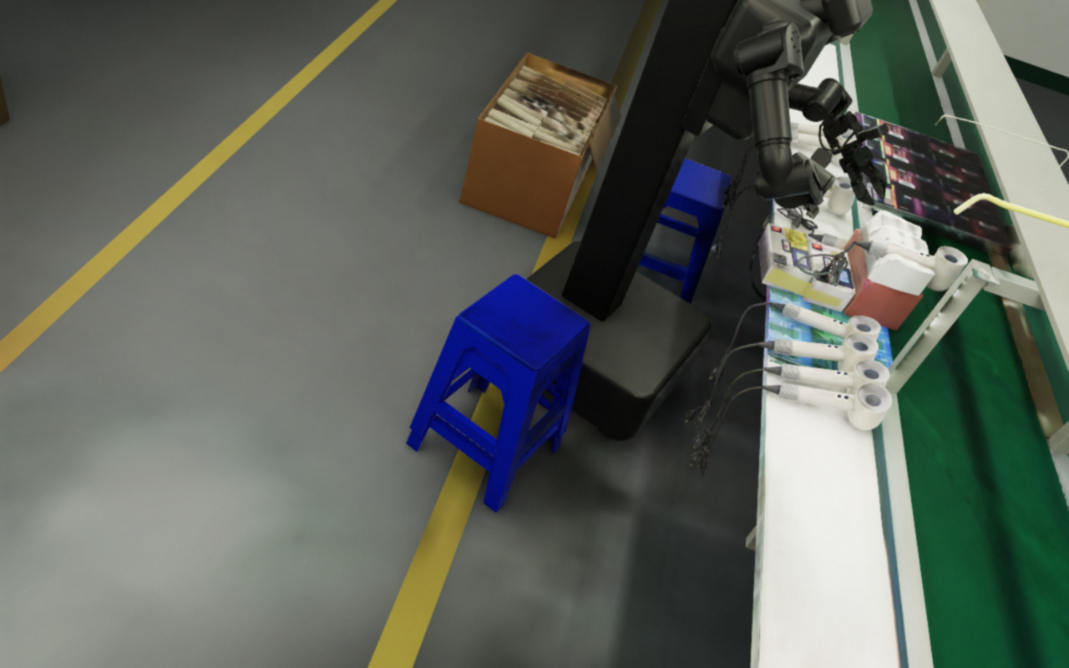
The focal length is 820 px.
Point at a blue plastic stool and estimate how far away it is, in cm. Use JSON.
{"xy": [505, 341], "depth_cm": 223.7}
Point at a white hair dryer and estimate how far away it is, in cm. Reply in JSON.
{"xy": [862, 403], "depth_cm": 188.9}
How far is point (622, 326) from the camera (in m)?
2.826
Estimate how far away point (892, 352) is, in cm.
222.5
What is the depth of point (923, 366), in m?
2.216
